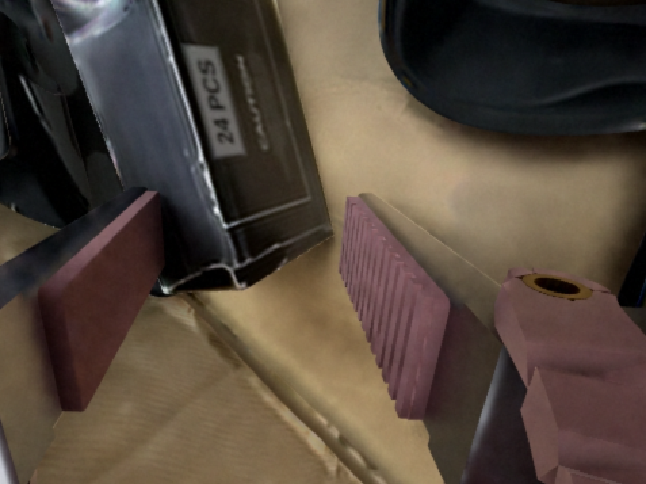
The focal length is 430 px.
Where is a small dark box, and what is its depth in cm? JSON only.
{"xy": [187, 126], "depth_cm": 9.2}
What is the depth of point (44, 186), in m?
0.128
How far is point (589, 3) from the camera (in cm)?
8.6
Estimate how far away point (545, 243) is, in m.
0.104
